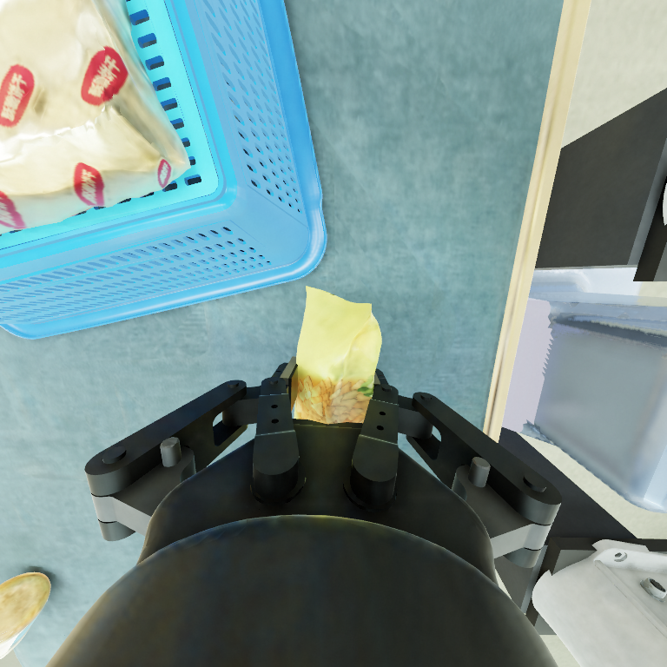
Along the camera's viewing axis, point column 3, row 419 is 10.4 inches out.
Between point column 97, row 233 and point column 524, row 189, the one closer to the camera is point column 97, row 233.
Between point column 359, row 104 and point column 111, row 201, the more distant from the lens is point column 359, row 104.
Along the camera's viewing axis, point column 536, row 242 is 8.2 inches out.
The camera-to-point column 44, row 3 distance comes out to 2.6 inches.
